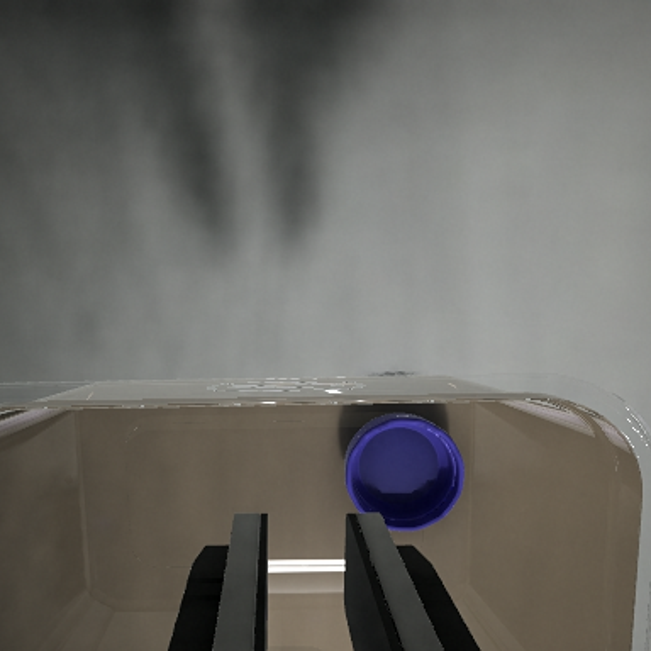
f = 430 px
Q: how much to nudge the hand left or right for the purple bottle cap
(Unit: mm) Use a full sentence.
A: The lateral move that lines the hand up with the purple bottle cap is 43 millimetres right.
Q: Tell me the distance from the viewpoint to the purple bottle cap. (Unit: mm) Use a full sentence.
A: The purple bottle cap appears at a camera distance of 151 millimetres.
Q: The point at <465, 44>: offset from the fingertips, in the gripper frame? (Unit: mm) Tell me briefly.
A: You'd move 57 millimetres right, 133 millimetres up and 71 millimetres forward.
